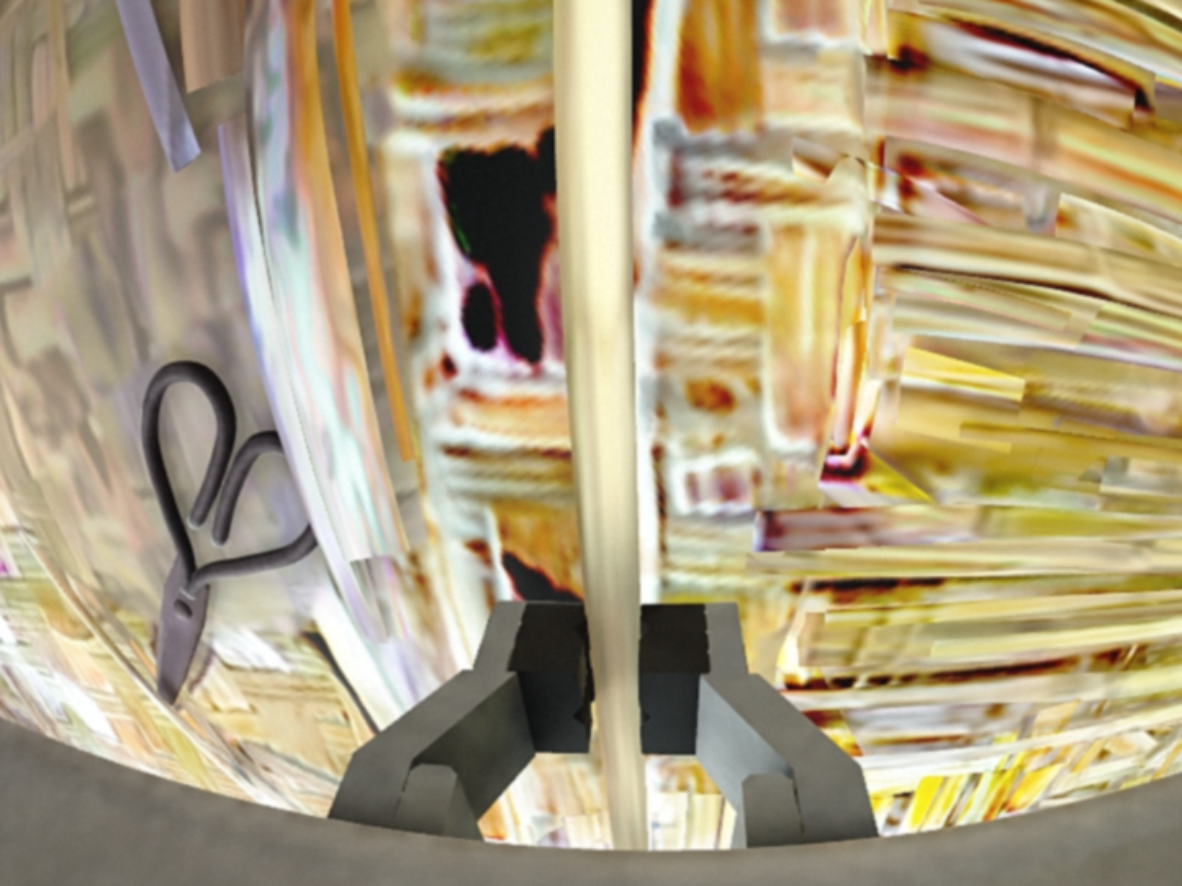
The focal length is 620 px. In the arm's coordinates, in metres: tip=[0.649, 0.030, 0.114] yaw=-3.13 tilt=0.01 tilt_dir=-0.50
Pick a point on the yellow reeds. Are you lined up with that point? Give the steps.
Yellow reeds: pixel (744, 87)
Spot straight below the gripper: (634, 470)
Offset right in the image ≈ 0.023 m
Offset up in the image ≈ 0.088 m
Image right, in the arm's axes = (cos(yaw), sin(yaw)) = (cos(-3.13), sin(-3.13)) = (-1.000, -0.012)
Image up, in the arm's axes = (-sin(yaw), cos(yaw)) = (0.012, -1.000)
Move = offset right × image right + offset up × image up = 0.023 × (-1.000, -0.012) + 0.088 × (0.012, -1.000) = (-0.022, -0.088) m
Target = tip + move = (0.649, 0.030) + (-0.022, -0.088) = (0.627, -0.058) m
Length of the move = √((-0.022)² + (-0.088)²) = 0.091 m
Lined up (within 0.02 m)? 0.091 ≥ 0.02, so no
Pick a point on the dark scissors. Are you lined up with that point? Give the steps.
Dark scissors: pixel (189, 598)
Spot straight below the gripper: (634, 470)
Offset right in the image ≈ -0.155 m
Offset up in the image ≈ -0.042 m
Image right, in the arm's axes = (cos(yaw), sin(yaw)) = (cos(-3.13), sin(-3.13)) = (-1.000, -0.012)
Image up, in the arm's axes = (-sin(yaw), cos(yaw)) = (0.012, -1.000)
Move = offset right × image right + offset up × image up = -0.155 × (-1.000, -0.012) + (-0.042) × (0.012, -1.000) = (0.154, 0.044) m
Target = tip + move = (0.649, 0.030) + (0.154, 0.044) = (0.803, 0.074) m
Length of the move = √(0.154² + 0.044²) = 0.160 m
Lined up (within 0.02 m)? 0.160 ≥ 0.02, so no
